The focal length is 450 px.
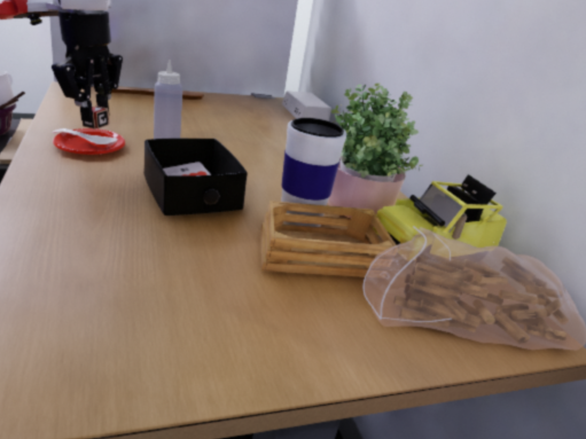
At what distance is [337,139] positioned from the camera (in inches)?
25.61

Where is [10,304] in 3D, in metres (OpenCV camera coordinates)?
(-0.306, 0.092, 0.473)

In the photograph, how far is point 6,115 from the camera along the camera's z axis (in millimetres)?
1149

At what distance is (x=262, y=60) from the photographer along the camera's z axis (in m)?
1.439

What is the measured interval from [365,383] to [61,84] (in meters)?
0.626

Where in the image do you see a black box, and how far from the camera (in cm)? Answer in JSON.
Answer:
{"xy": [228, 179], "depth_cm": 70.9}

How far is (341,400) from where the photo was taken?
44.6 centimetres

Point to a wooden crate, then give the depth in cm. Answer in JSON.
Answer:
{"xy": [290, 240], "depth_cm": 59.5}

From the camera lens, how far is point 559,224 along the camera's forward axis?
0.668 meters

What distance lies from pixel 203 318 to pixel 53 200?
348 millimetres

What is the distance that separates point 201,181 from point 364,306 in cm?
30.3

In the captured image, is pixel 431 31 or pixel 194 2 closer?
pixel 431 31

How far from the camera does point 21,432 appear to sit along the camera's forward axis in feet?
1.162

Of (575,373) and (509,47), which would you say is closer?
(575,373)

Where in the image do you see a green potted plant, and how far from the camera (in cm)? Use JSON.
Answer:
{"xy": [367, 159], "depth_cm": 72.8}

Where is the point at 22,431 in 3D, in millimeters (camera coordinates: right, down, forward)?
(-219, 171, 355)

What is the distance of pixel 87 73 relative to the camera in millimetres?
714

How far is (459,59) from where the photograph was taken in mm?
844

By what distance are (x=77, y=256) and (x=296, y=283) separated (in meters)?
0.285

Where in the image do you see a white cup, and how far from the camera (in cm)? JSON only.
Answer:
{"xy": [303, 159], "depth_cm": 66.2}

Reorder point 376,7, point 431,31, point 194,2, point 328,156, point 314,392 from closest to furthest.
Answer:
point 314,392 → point 328,156 → point 431,31 → point 376,7 → point 194,2
